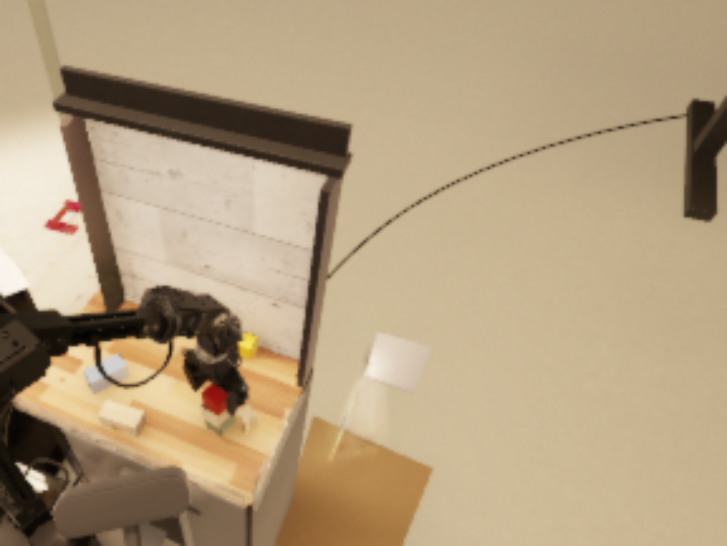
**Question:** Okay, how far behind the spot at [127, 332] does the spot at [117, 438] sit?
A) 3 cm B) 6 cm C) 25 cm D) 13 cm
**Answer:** C

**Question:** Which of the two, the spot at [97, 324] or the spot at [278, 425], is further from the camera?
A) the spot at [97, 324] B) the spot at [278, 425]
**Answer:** B

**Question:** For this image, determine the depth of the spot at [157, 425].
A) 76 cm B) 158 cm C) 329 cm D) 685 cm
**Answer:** A

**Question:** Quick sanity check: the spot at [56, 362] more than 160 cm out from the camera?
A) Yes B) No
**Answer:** B

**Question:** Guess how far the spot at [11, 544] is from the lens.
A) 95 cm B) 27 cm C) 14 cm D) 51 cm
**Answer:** D

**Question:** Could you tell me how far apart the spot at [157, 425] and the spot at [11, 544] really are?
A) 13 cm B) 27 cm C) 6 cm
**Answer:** B

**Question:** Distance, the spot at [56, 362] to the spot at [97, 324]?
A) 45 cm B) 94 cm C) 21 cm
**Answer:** A

